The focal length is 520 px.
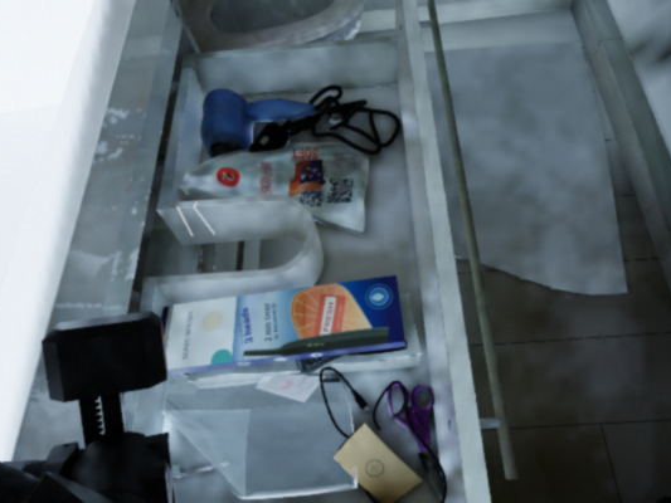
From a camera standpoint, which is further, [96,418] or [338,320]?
[338,320]

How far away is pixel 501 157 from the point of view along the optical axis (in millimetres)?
1502

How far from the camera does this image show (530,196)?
142.5cm

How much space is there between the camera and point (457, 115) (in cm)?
160.1

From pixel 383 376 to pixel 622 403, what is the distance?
0.811 m

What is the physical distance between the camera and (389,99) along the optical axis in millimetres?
840

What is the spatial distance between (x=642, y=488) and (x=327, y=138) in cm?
97.1

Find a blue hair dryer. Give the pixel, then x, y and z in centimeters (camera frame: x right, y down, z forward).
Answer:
(233, 111), at (-15.1, -20.8, 77.4)

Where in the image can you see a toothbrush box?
(344, 325)

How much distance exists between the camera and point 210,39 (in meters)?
1.251

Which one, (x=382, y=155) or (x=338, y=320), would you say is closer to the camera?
(x=338, y=320)

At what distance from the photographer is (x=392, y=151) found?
0.788 metres

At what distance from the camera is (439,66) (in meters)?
0.648

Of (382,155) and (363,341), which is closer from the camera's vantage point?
(363,341)

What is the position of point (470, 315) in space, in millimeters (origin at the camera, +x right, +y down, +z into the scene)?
(340, 160, 1295)

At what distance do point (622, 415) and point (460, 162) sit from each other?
886 mm

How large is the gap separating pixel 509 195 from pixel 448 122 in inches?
35.70

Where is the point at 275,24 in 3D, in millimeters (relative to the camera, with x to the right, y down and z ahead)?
(-170, -642, 1471)

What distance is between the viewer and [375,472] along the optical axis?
550mm
